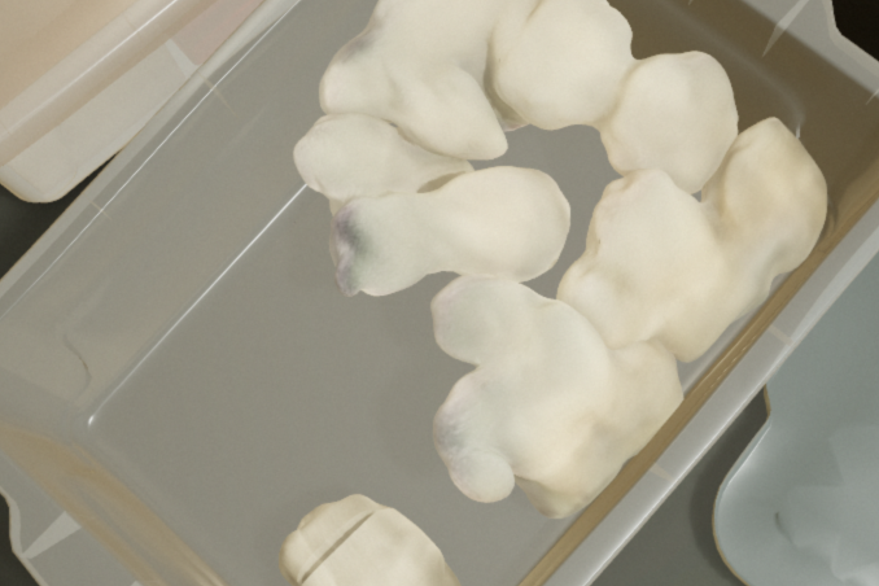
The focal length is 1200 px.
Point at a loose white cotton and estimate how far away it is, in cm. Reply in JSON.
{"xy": [490, 81], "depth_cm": 59.3}
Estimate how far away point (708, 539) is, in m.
0.591
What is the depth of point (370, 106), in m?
0.578
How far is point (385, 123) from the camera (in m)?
0.583
